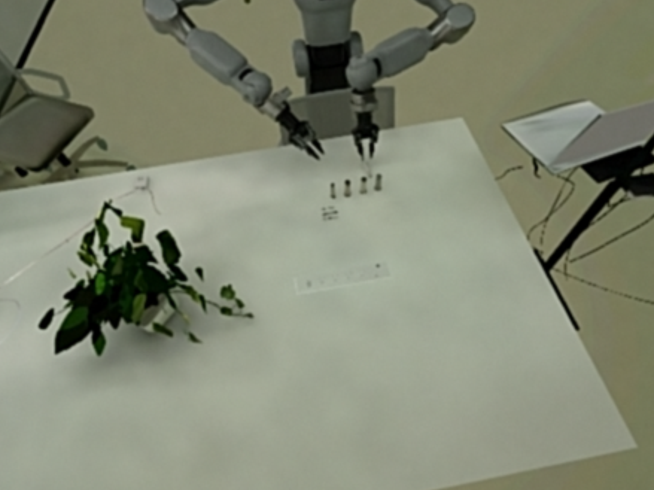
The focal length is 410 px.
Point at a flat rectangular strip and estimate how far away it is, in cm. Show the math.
Location: (310, 283)
Edges: (295, 286), (390, 269)
Span in the image = √((390 - 295)² + (286 - 269)²) = 97 px
Actual span ≈ 29.4 cm
Distance = focal length × actual span / span in the image = 410 × 29.4 / 97 = 124.3 cm
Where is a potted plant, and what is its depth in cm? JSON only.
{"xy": [151, 292], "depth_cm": 106.7}
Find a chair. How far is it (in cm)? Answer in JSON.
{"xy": [17, 116], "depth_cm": 215.9}
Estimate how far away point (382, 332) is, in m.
1.161
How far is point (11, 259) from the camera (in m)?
1.364
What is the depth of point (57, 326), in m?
1.222
